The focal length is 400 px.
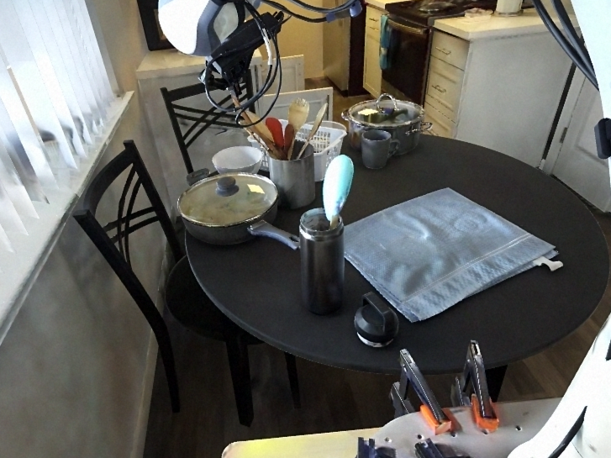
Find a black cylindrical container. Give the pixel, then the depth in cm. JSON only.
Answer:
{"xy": [325, 285], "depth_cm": 77.7}

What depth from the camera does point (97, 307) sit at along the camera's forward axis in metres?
1.137

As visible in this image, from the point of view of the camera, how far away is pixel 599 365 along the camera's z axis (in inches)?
12.29

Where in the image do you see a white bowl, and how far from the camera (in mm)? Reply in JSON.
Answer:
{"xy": [228, 157], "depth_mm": 1291}

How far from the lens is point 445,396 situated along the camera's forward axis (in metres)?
1.519

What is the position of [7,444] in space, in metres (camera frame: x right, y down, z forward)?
(-0.529, 0.383, 0.679)

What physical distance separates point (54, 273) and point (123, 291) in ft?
1.615

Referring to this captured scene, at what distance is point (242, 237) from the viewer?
3.291 feet

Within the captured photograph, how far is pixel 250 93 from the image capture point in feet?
6.480

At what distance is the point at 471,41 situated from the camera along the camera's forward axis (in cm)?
226.8

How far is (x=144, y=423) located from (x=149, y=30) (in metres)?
2.076

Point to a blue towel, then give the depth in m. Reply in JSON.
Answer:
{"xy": [435, 247], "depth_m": 0.983}

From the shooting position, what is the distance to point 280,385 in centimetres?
155.4

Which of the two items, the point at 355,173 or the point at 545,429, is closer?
the point at 545,429

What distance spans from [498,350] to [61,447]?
0.923m

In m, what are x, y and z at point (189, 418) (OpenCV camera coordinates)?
(-0.424, 0.684, 1.448)

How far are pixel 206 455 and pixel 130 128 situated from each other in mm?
1355

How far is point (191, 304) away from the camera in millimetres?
1257

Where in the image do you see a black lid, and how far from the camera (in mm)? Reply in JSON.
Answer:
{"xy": [380, 333], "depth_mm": 737}

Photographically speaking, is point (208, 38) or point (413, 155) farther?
point (413, 155)

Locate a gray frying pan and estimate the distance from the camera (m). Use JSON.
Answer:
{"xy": [234, 234], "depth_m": 0.986}

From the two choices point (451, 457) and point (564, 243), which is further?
point (564, 243)
